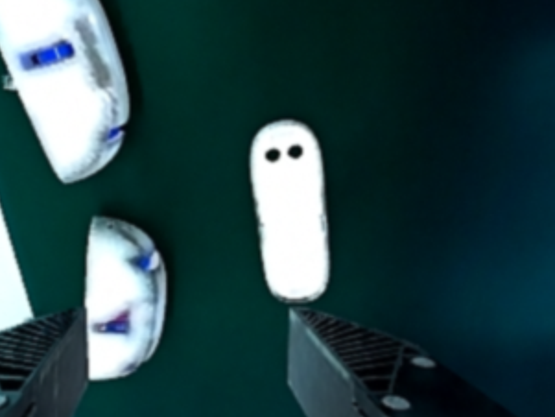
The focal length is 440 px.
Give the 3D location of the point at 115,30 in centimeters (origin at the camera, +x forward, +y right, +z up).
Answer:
(17.2, -6.9, 7.5)

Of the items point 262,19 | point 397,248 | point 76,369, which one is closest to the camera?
point 76,369

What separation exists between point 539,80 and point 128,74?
0.560ft

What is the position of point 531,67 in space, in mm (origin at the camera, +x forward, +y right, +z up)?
(206, 98, 58)

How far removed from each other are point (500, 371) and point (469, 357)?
22 mm

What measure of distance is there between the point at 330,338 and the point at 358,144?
108mm

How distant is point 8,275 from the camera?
220 millimetres

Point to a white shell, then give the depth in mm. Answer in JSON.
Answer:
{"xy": [133, 266], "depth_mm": 196}

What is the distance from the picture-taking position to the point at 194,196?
0.211 metres

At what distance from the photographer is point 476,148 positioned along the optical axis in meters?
0.220

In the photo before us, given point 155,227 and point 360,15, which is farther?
point 155,227

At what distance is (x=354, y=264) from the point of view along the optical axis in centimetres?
24.1

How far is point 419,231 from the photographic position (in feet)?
0.776

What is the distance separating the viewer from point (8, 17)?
0.138 meters

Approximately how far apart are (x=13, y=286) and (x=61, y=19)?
0.156m

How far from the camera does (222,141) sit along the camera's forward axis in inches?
7.90

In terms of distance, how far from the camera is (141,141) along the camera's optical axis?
0.195 metres

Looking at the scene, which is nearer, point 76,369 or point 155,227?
point 76,369
